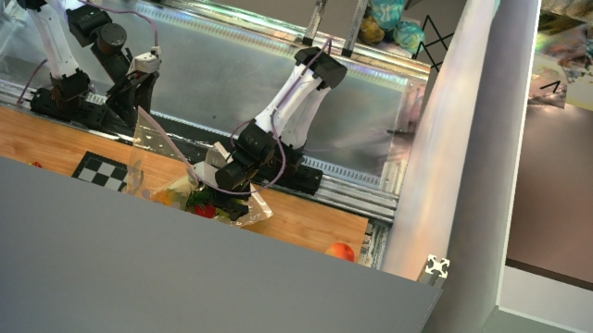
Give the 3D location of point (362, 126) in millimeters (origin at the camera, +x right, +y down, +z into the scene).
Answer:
(188, -114, 2652)

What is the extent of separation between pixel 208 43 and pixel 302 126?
579mm

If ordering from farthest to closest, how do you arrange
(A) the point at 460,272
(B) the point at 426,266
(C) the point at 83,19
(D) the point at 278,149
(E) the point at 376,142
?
1. (E) the point at 376,142
2. (D) the point at 278,149
3. (C) the point at 83,19
4. (A) the point at 460,272
5. (B) the point at 426,266

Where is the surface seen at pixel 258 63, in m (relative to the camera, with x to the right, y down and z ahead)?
(-0.112, -0.302, 2.740)

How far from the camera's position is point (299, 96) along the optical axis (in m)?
2.18

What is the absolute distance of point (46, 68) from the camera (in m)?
2.61

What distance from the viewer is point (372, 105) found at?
2.70 metres

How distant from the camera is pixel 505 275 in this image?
2.42m

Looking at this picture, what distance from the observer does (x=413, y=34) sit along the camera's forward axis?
2903mm

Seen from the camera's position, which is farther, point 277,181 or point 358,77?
point 358,77

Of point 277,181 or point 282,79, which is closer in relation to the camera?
point 277,181

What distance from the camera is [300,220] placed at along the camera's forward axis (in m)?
2.43

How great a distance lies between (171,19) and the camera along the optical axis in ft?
9.17

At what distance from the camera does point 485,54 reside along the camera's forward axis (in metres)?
2.21

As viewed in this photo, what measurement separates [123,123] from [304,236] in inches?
23.02

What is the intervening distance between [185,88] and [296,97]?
56.7 cm

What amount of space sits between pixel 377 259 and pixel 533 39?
98.6 centimetres

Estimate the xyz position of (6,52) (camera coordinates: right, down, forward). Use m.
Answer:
(-0.813, -0.321, 2.630)

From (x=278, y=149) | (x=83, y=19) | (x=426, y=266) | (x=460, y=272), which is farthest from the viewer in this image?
(x=278, y=149)

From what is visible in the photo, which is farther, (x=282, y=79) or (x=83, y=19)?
(x=282, y=79)

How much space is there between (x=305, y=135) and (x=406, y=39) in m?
0.68

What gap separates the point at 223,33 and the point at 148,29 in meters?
0.22

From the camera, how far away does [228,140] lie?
255.0cm
